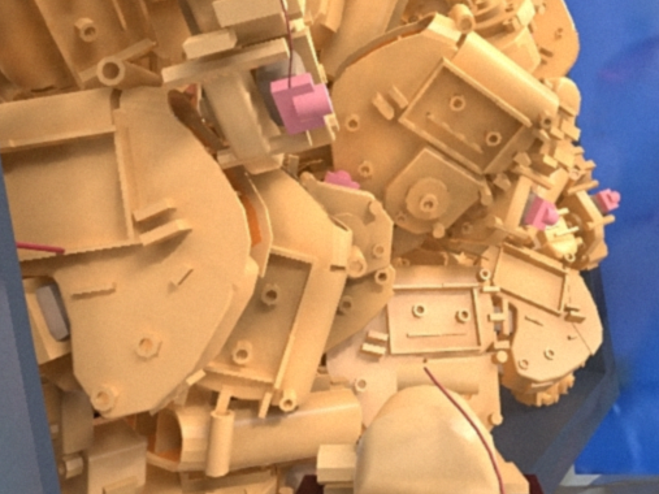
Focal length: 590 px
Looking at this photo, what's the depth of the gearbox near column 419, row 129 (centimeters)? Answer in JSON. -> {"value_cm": 21.1}
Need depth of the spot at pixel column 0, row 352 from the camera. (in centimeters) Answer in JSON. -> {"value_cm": 12.6}
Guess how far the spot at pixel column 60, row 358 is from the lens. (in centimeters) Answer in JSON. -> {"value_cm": 17.1}
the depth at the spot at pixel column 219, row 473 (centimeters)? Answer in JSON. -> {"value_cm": 18.8}
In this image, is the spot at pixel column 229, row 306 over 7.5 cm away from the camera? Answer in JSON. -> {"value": true}
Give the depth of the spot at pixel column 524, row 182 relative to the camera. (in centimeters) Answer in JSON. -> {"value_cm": 22.5}
